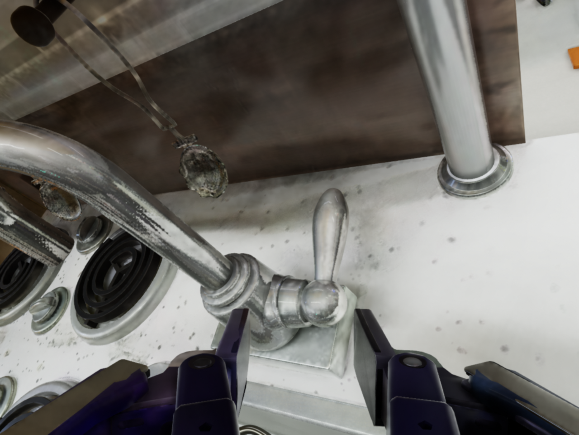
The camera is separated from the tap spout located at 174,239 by 17cm.
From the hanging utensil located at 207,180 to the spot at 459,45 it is 18cm.
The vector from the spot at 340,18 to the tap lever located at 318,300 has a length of 15cm.
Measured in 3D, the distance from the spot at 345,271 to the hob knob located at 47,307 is 33cm.
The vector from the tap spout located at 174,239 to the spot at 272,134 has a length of 16cm.
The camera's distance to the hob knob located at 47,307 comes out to 39cm.
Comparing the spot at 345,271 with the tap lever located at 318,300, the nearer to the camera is the tap lever located at 318,300.
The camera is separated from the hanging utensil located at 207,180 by 27cm.
